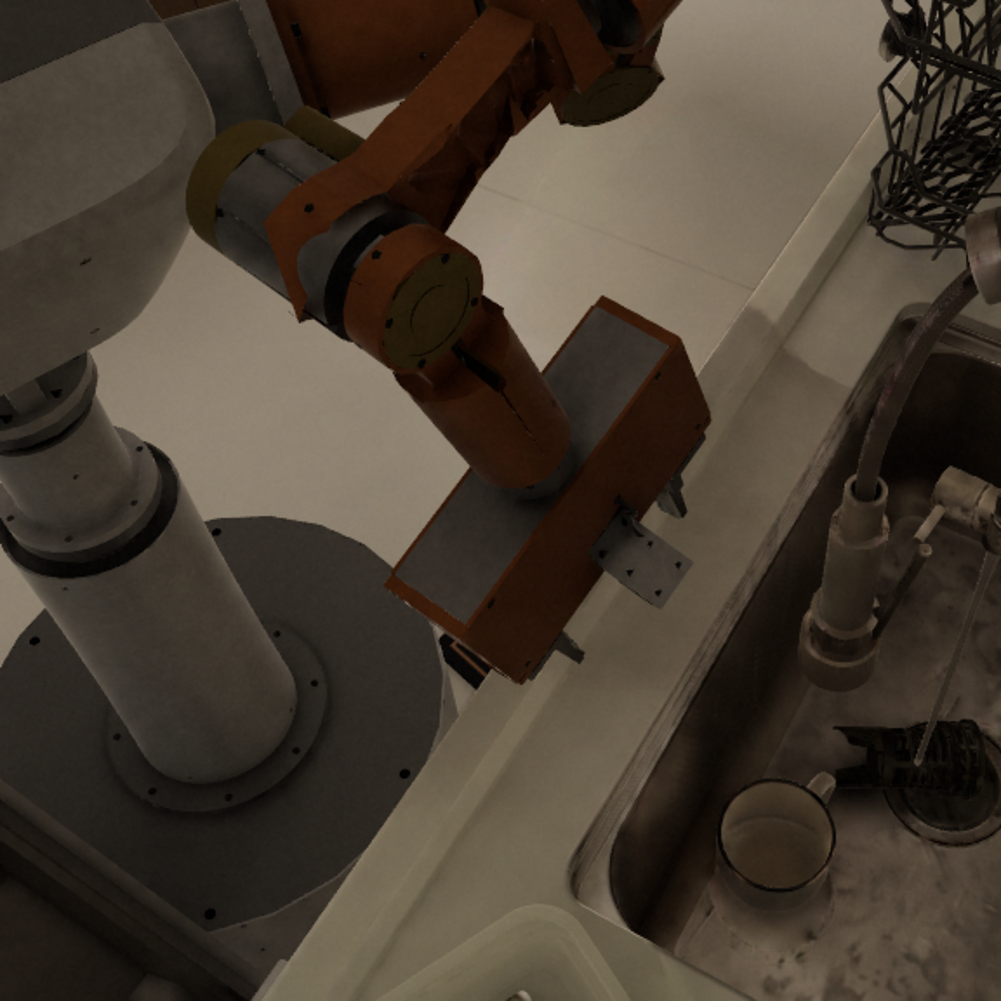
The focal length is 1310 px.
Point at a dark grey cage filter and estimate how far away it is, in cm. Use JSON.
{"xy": [944, 755], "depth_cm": 116.4}
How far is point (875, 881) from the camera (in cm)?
109.2
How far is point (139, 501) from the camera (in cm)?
115.2
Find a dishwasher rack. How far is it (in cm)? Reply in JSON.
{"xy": [914, 33], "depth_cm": 106.7}
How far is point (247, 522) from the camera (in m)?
1.692
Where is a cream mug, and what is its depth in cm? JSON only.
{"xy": [758, 828], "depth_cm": 104.4}
